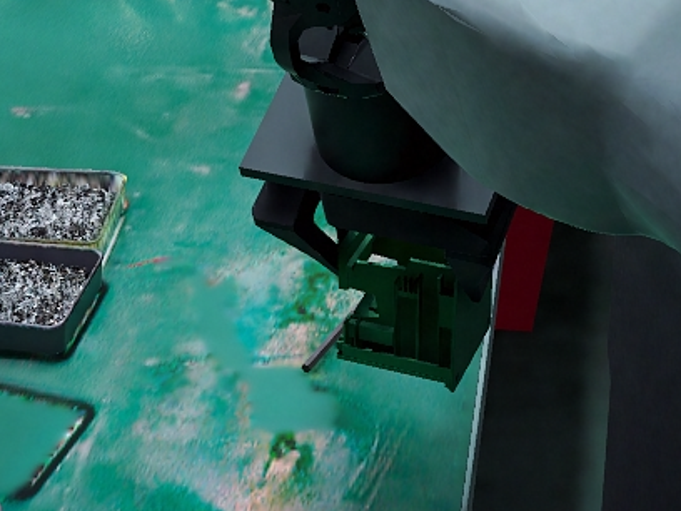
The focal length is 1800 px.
Between the surface at (306, 263) and the surface at (434, 244), which is nearer the lens?
the surface at (434, 244)
Between the surface at (254, 167) and the surface at (226, 219), which is nearer the lens?
the surface at (254, 167)
Between the surface at (346, 396) and the surface at (54, 177), which is nearer the lens?
the surface at (346, 396)
How much is the distance from the surface at (54, 177) to the surface at (434, 244)? In cm, please. A rough figure will do.
40 cm
What's the z-distance of the surface at (141, 77) from the camera? In cm, please. A rough figure will do.
119 cm
How far off is the surface at (254, 167) from the surface at (306, 263)? In cm, please. A rough figure will do.
28 cm
